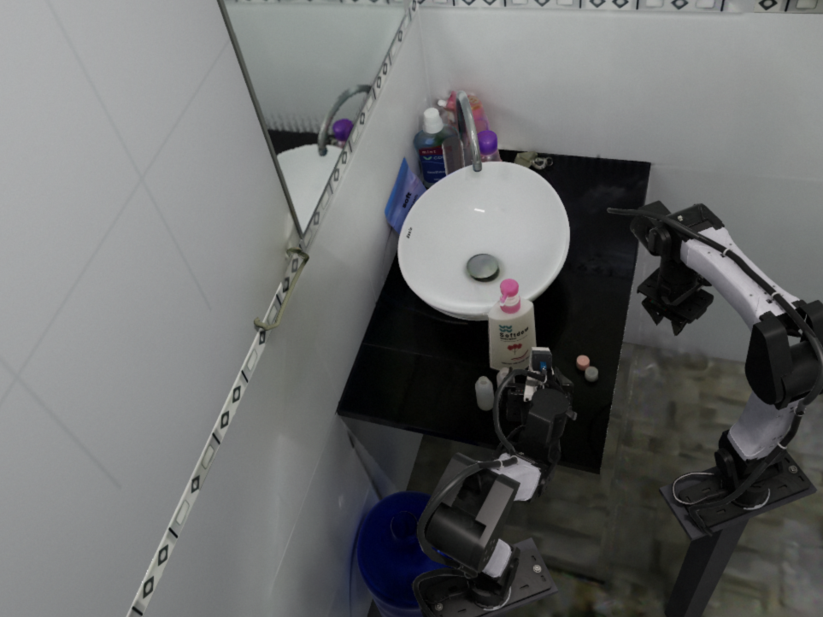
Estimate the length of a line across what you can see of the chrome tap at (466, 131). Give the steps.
Real size ≈ 17.5 cm
Edges: (459, 90), (474, 171)
Size in the image = sqrt((474 - 459)^2 + (171 - 90)^2) = 82 px
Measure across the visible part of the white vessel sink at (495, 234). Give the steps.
Real size ≈ 36.1 cm
Edges: (401, 273), (564, 207)
Size in the image = sqrt((564 - 401)^2 + (273 - 207)^2) = 176 px
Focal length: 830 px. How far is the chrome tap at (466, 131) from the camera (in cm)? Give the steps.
Distance from the camera = focal length * real size / size in the image = 830 * 17.5 / 82 = 177.1 cm
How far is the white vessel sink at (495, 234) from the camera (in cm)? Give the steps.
Distance from the camera = focal length * real size / size in the image = 830 * 36.1 / 176 = 170.2 cm
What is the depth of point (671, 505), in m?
1.401
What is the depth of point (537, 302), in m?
1.717
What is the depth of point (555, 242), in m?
1.704
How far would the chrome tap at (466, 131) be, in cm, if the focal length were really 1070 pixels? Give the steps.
Distance from the camera = focal length * real size / size in the image = 1070 * 17.5 / 82 = 228.4 cm
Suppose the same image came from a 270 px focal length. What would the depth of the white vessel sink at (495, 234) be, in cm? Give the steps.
Distance from the camera = focal length * real size / size in the image = 270 * 36.1 / 176 = 55.4 cm
